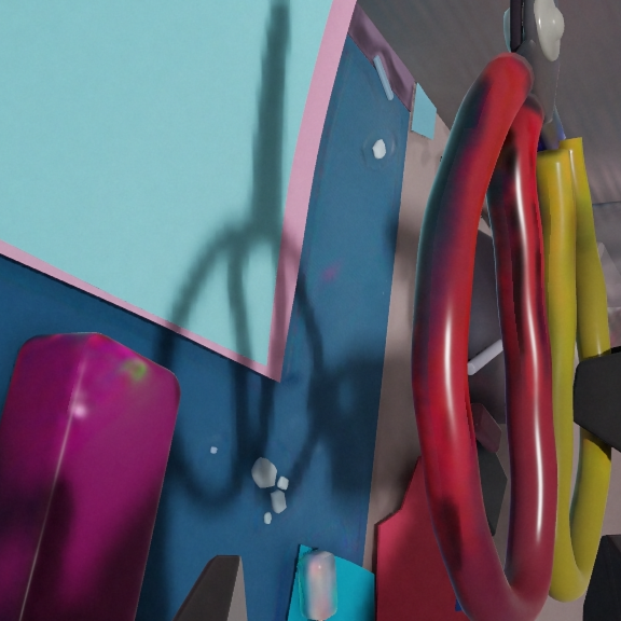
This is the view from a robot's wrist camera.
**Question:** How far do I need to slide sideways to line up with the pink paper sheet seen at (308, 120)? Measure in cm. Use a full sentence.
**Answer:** The side-to-side move that centers the gripper on the pink paper sheet seen at (308, 120) is 2.0 centimetres left.

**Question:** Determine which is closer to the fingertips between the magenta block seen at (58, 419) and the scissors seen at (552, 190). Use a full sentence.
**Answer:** Of the magenta block seen at (58, 419) and the scissors seen at (552, 190), the one with less distance to the fingertips is the scissors.

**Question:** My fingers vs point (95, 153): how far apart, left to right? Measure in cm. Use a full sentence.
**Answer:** The left-right offset of point (95, 153) with respect to the end effector is 8.6 centimetres left.

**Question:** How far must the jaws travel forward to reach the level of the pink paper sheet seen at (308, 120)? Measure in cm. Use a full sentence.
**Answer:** Projected onto the approach axis, the distance from the fingertips to the pink paper sheet seen at (308, 120) comes to 31.3 centimetres.

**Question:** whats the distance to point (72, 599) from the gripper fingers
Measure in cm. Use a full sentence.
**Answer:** The gap between the jaw tips and point (72, 599) is about 15.8 centimetres.

